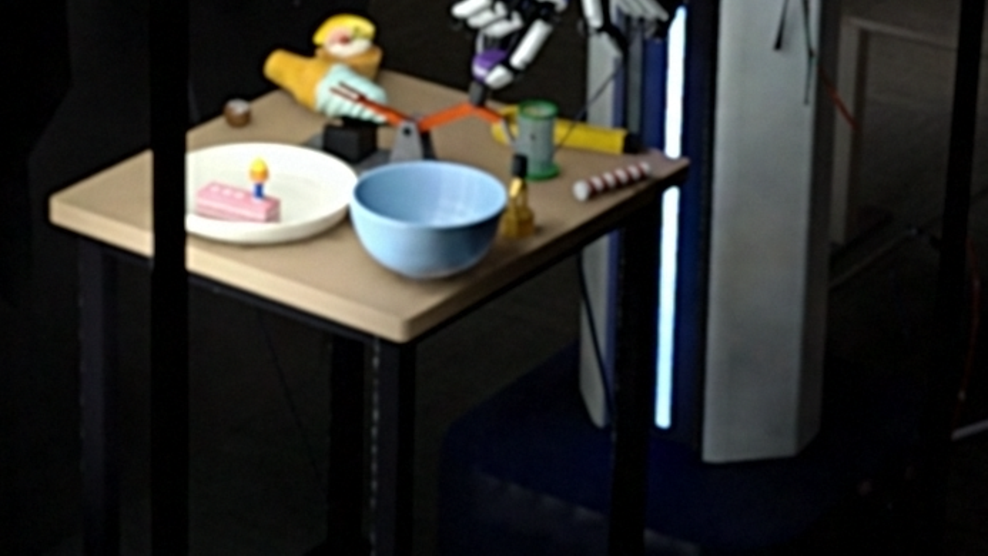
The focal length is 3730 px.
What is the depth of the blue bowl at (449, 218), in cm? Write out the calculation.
True span ~ 13.7 cm
Edges: (354, 220), (501, 220)
Apparent span = 501 - 354 = 147 px
Depth = focal length * true span / apparent span = 3730 * 13.7 / 147 = 347.6 cm
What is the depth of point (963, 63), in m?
3.43
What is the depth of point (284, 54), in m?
3.90
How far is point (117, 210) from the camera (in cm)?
364.8
